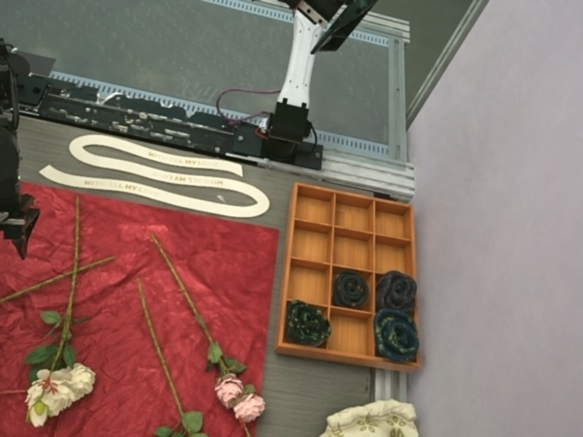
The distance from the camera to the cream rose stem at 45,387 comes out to 0.712 m.
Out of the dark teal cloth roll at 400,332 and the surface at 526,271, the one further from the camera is the dark teal cloth roll at 400,332.
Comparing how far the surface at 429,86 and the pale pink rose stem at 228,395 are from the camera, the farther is the surface at 429,86.
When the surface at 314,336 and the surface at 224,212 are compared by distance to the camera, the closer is the surface at 314,336.
